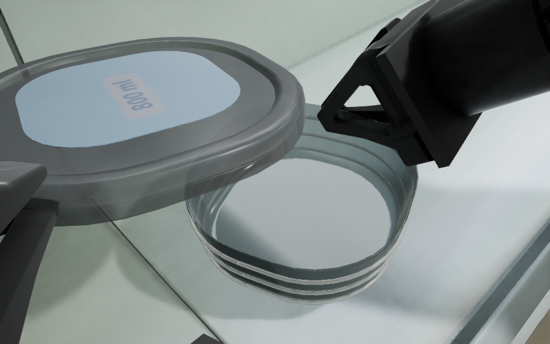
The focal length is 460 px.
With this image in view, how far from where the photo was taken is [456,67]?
0.223 metres

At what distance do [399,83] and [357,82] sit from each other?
52 mm

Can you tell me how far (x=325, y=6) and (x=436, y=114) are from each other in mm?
311

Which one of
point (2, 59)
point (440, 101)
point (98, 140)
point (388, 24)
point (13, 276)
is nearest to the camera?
point (13, 276)

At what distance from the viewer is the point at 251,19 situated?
0.437m

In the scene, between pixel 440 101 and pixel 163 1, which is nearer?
pixel 440 101

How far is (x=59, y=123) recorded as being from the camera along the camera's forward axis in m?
0.181

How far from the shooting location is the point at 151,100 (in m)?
0.196

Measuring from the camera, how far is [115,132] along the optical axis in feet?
0.569

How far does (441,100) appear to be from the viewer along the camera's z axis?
237 millimetres

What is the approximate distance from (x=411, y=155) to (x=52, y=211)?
176 millimetres

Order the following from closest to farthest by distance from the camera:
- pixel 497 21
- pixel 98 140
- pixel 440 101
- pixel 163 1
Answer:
pixel 98 140, pixel 497 21, pixel 440 101, pixel 163 1

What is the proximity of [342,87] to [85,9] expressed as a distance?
0.190 meters

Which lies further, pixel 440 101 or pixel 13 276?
pixel 440 101

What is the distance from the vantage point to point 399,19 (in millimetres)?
280

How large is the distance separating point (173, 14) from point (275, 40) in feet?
0.418

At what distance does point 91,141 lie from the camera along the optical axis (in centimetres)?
16.8

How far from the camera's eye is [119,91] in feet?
0.674

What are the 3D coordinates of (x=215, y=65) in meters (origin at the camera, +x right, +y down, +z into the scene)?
(-0.030, -0.052, 0.228)

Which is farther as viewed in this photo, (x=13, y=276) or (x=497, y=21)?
(x=497, y=21)

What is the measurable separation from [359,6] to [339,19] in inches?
1.38

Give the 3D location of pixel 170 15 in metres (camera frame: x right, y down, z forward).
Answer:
(-0.085, -0.127, 0.375)

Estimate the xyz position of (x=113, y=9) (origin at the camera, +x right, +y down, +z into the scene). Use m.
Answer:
(-0.119, -0.119, 0.339)
